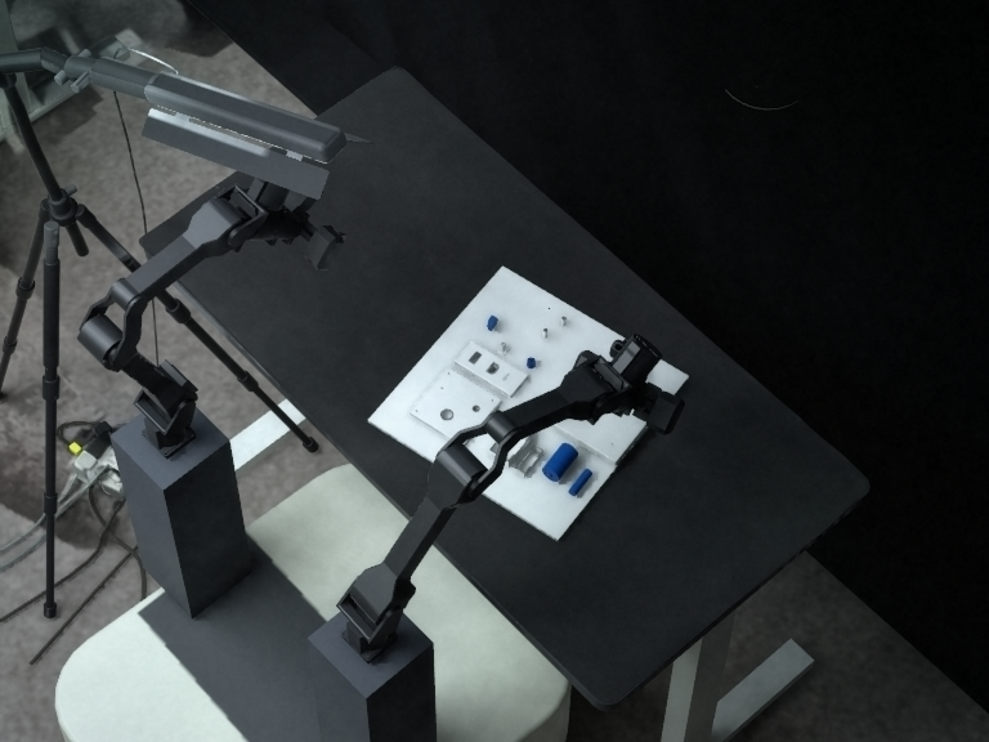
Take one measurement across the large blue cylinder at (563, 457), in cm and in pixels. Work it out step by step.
Actual size ≈ 6.6 cm
Endpoints: (548, 477), (572, 446)
Size in pixels = √((572 - 548)² + (477 - 446)²) = 39 px
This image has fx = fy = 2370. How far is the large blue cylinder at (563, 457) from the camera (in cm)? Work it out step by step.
Distance = focal length × actual size / size in pixels = 2370 × 6.6 / 39 = 401.1 cm
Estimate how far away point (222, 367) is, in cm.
488.0
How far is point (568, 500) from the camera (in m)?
3.826
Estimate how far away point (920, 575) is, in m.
4.609
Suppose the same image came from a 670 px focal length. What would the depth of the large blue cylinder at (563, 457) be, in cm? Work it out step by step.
Distance = focal length × actual size / size in pixels = 670 × 6.6 / 39 = 113.4 cm
